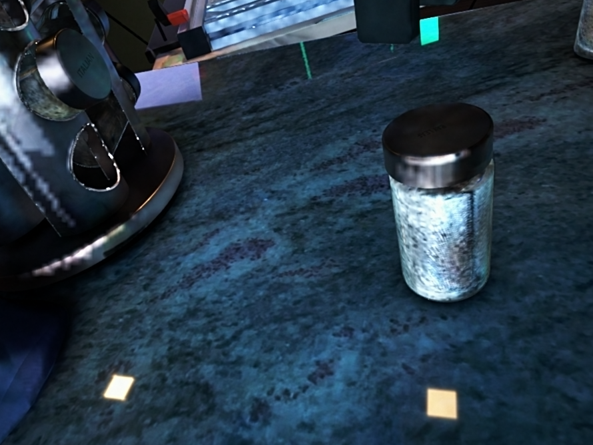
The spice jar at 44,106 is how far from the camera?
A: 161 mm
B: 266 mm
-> B
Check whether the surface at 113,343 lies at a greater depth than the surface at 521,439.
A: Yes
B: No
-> A
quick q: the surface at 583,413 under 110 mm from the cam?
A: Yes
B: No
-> B
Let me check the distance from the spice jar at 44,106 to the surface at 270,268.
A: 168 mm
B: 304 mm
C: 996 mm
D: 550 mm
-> A
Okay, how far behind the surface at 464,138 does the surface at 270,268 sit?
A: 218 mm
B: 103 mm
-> B
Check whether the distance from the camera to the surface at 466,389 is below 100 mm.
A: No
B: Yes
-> A
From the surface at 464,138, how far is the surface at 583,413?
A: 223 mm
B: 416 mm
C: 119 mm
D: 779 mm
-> C
